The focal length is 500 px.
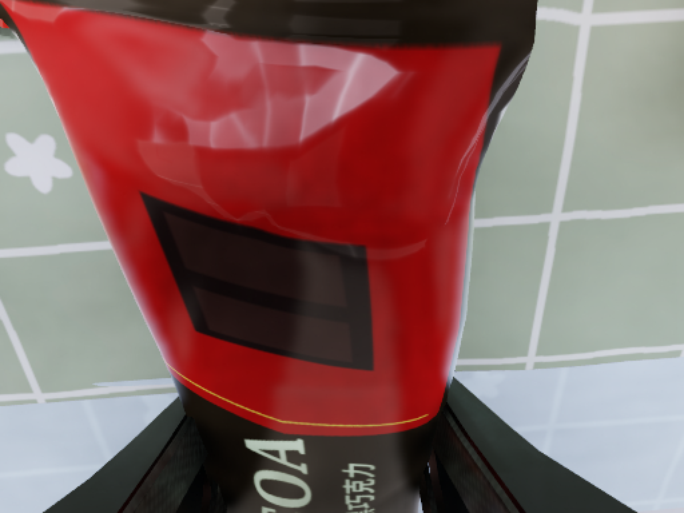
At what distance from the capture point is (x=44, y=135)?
0.369 ft

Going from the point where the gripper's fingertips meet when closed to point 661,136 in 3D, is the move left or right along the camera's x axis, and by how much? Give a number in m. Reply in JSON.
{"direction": "right", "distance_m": 0.083}

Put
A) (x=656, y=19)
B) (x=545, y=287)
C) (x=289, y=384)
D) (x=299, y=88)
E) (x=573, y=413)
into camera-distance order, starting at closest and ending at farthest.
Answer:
(x=299, y=88), (x=289, y=384), (x=656, y=19), (x=545, y=287), (x=573, y=413)

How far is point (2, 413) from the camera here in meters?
0.153

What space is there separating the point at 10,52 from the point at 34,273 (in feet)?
0.181

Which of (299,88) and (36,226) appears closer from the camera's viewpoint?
(299,88)

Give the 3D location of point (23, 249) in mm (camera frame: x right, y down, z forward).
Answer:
(-81, -2, 127)

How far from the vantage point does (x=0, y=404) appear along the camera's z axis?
5.90 inches

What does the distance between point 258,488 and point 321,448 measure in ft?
0.058

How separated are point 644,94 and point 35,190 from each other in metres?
0.146

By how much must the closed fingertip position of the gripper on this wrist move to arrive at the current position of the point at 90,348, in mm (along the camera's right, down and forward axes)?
(-67, -2, 43)

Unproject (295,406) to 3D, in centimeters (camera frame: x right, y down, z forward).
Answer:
(-0.6, 2.1, 7.0)

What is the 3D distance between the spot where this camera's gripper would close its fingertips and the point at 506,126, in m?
0.075

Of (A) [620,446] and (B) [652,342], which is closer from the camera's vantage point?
(B) [652,342]

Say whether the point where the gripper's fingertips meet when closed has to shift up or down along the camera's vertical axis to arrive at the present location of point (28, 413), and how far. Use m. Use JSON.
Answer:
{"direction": "down", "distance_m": 0.020}

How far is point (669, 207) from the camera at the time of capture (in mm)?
129

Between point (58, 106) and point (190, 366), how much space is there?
37 millimetres

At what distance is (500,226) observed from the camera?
12.9 cm

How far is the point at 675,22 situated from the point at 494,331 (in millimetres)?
87

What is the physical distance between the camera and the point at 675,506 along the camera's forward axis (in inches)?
7.79

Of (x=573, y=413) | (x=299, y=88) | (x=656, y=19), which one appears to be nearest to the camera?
(x=299, y=88)

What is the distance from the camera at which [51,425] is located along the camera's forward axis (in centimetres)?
15.6

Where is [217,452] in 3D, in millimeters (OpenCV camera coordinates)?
(-21, 33, 83)

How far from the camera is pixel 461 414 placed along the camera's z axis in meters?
0.078

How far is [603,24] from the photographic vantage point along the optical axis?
10.8cm

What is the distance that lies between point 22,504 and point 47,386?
59 millimetres

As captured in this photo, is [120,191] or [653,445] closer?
[120,191]
